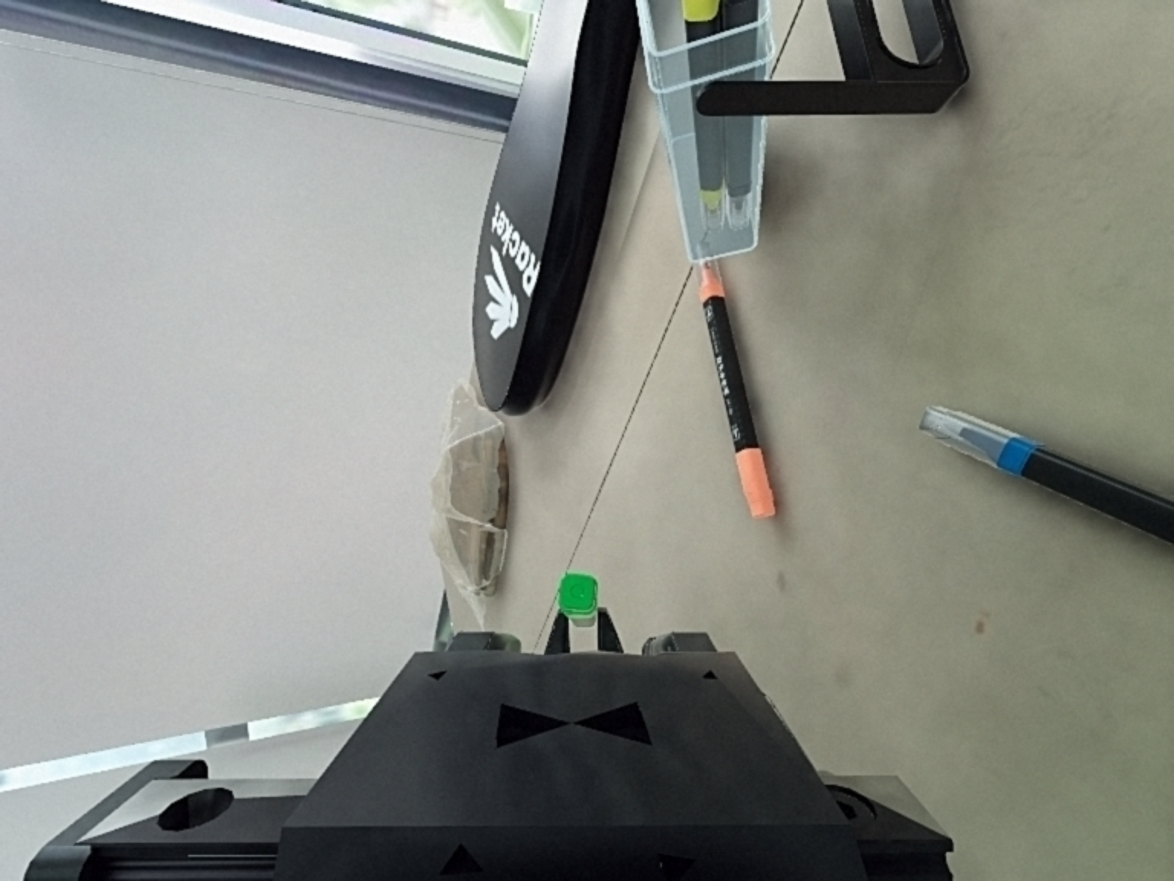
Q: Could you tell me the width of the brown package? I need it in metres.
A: 0.08 m.
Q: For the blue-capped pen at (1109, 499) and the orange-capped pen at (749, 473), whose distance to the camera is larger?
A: The orange-capped pen.
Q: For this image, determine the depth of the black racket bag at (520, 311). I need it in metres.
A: 0.46 m.
